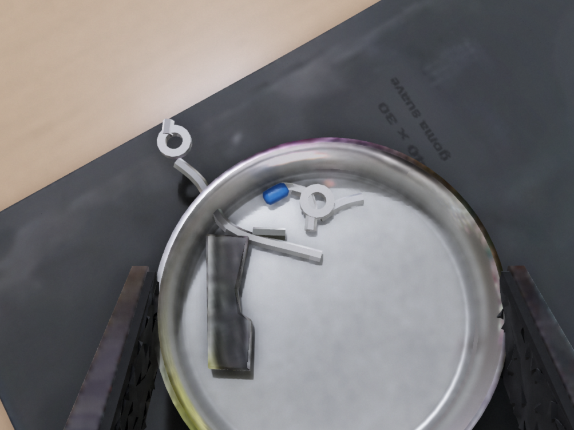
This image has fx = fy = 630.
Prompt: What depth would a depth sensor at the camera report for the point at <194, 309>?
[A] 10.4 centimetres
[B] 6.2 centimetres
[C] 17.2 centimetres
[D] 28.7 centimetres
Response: [C]

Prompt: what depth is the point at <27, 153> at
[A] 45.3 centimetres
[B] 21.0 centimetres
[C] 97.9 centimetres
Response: [B]

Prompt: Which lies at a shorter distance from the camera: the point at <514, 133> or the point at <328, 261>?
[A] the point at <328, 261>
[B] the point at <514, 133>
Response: [A]

